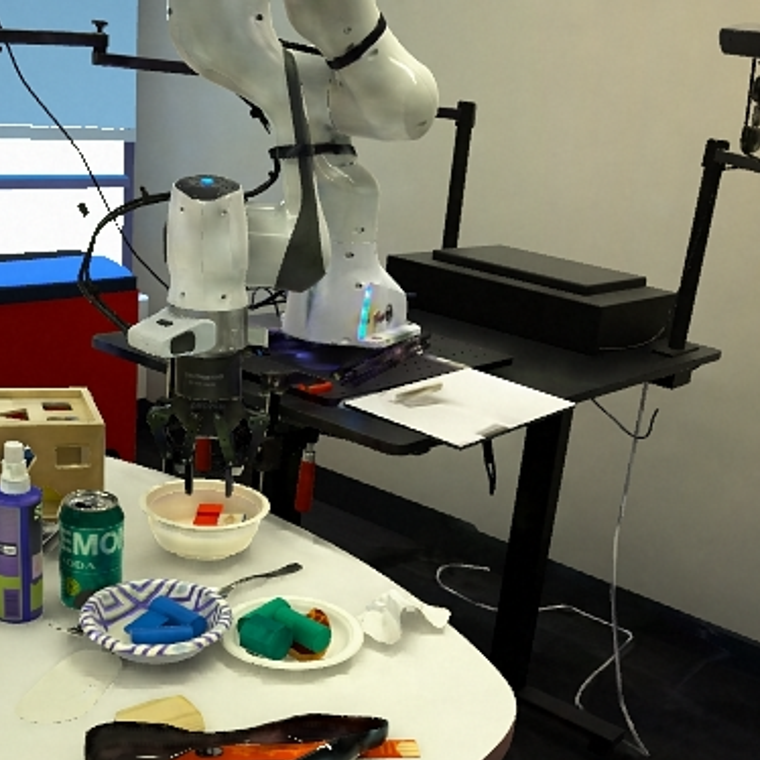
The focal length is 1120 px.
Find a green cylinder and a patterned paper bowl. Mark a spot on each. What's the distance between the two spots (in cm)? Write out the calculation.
Green cylinder: pixel (315, 639), depth: about 113.3 cm
Patterned paper bowl: pixel (98, 620), depth: about 113.2 cm
Offset across the image: about 22.1 cm
Depth offset = 113.3 - 113.2 = 0.1 cm
Straight-line distance = sqrt(offset across the image^2 + depth offset^2) = sqrt(22.1^2 + 0.1^2) = 22.1 cm
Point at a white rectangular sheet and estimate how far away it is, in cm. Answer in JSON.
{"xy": [478, 395], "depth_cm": 159.5}
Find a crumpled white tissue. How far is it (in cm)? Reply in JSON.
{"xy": [385, 614], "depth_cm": 122.8}
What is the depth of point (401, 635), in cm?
118.7
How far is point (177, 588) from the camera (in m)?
1.196
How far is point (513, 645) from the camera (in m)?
2.444
